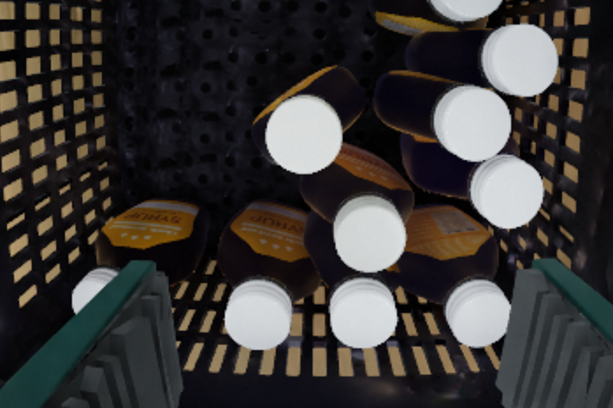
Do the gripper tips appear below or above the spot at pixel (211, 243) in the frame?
below
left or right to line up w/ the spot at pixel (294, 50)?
left
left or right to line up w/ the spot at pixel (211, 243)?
left
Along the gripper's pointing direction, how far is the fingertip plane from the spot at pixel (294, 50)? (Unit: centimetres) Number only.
32.4
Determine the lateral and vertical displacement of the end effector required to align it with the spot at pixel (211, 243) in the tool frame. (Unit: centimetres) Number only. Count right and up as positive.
[-10.3, -11.3]
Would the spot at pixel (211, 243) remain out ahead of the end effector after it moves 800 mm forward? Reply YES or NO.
NO
